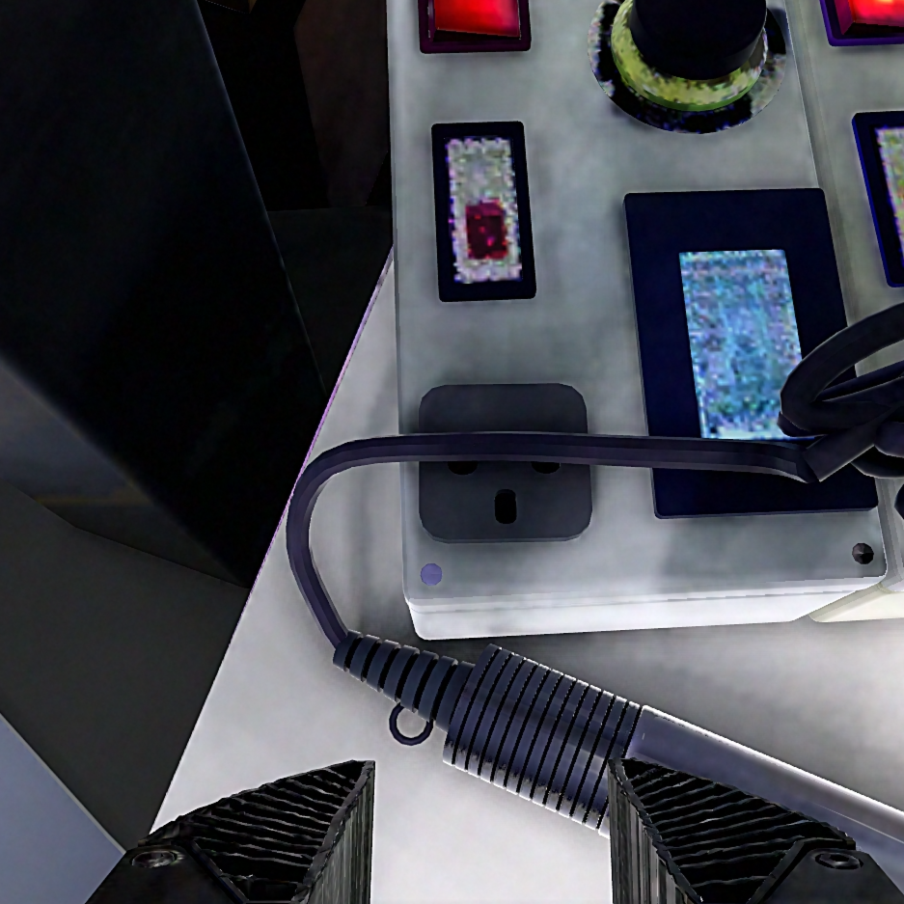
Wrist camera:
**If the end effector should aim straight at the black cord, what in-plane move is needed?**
Right: 2.0 inches; up: 2.6 inches.

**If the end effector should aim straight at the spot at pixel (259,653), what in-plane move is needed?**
Left: 2.5 inches; up: 0.4 inches.

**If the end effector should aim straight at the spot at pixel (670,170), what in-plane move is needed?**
Right: 1.9 inches; up: 5.5 inches.

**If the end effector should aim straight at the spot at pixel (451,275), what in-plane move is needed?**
Left: 0.4 inches; up: 4.3 inches.

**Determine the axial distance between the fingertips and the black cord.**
0.9 inches.

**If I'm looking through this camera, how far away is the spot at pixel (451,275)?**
10.1 inches.

